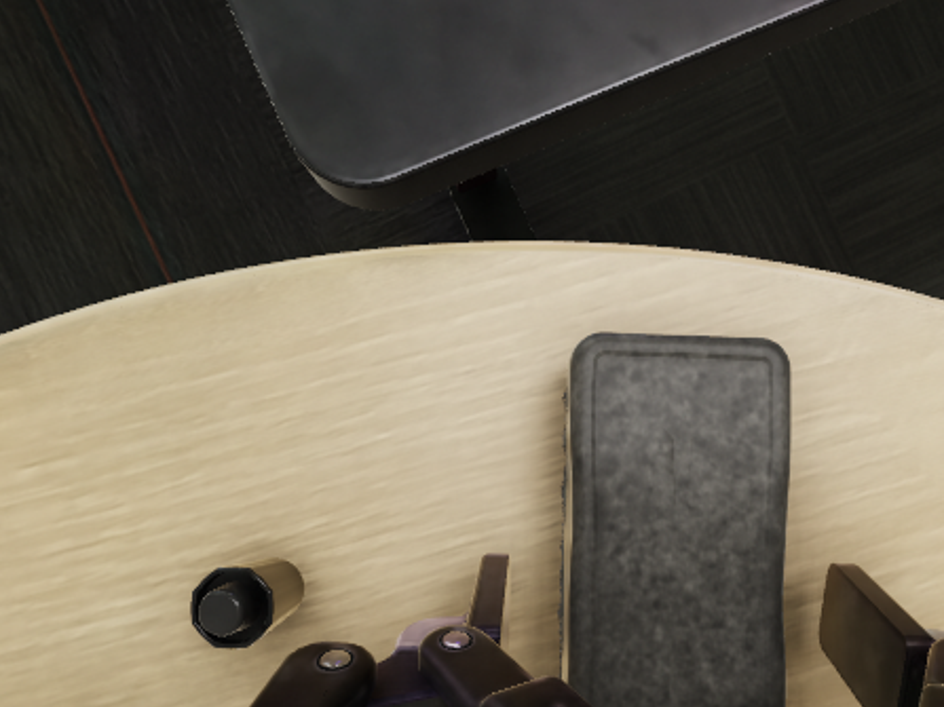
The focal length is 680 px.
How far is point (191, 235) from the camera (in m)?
0.85
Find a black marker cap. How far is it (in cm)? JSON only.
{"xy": [248, 604], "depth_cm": 14.6}
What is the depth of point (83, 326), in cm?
17.2
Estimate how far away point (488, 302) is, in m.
0.18
